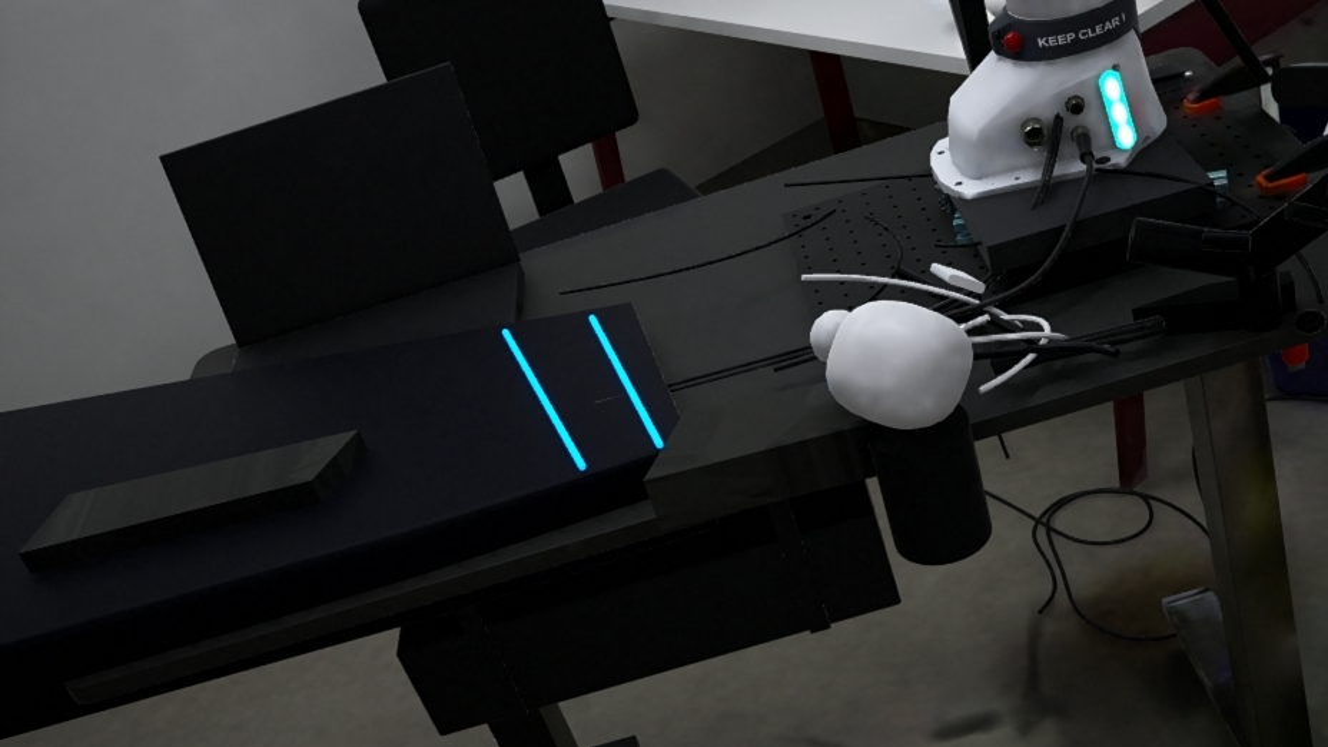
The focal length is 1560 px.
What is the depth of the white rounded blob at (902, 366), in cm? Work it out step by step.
True span ~ 12.6 cm
Endpoints: (810, 335), (965, 387)
Span in pixels = sqrt((965 - 810)**2 + (387 - 335)**2) = 163 px
Depth = focal length * true span / span in pixels = 1560 * 12.6 / 163 = 120.6 cm
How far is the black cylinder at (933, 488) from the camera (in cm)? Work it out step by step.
True span ~ 7.9 cm
Endpoints: (883, 502), (981, 476)
Span in pixels = sqrt((981 - 883)**2 + (502 - 476)**2) = 101 px
Depth = focal length * true span / span in pixels = 1560 * 7.9 / 101 = 122.0 cm
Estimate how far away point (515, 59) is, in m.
2.76
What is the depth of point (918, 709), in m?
2.25
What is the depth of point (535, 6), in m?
2.74
